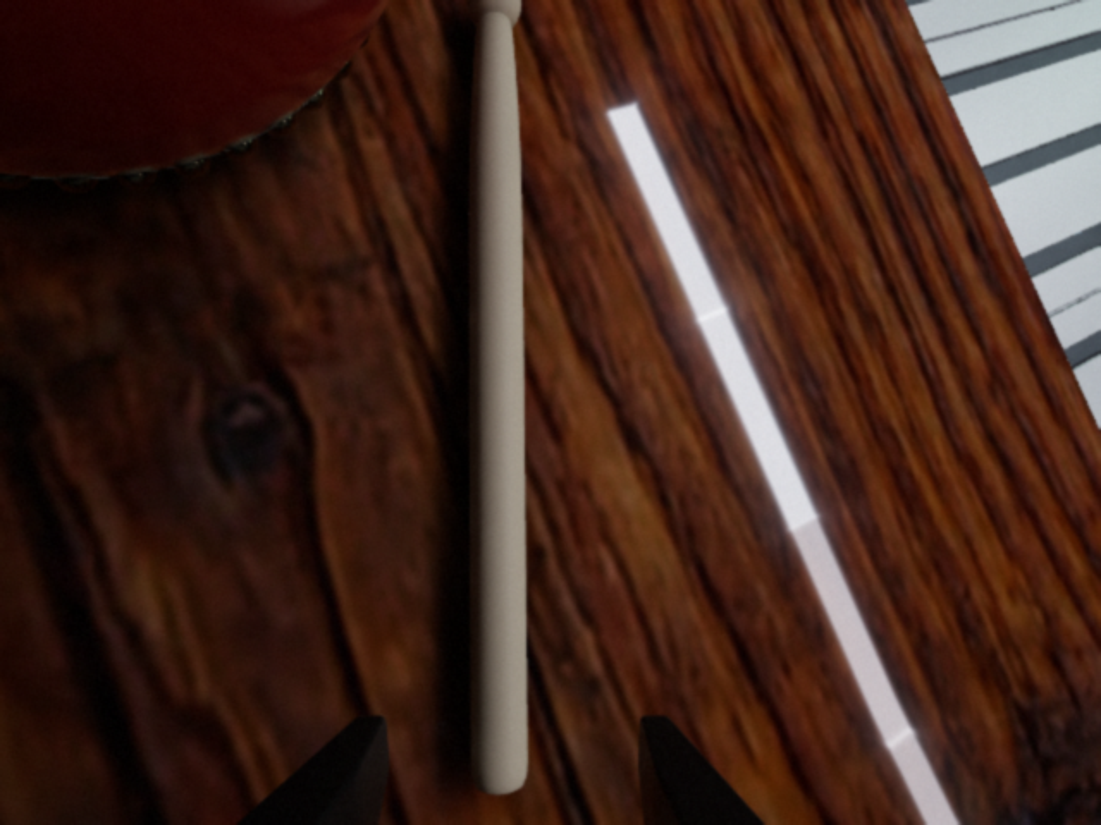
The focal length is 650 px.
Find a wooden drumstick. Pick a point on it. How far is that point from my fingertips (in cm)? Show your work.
Where the fingertips would meet: at (513, 744), depth: about 10.0 cm
Wooden drumstick: at (499, 334), depth: about 17.2 cm
Forward = object depth - fingertip depth = 17.2 - 10.0 = 7.2 cm
Right of the fingertips: about -0.8 cm
Down from the fingertips: about -7.2 cm
Distance = sqrt(forward^2 + right^2 + down^2) = sqrt(7.2^2 + (-0.8)^2 + (-7.2)^2) = 10.2 cm
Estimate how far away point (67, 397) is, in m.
0.157
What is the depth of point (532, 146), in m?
0.202
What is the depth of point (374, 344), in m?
0.179
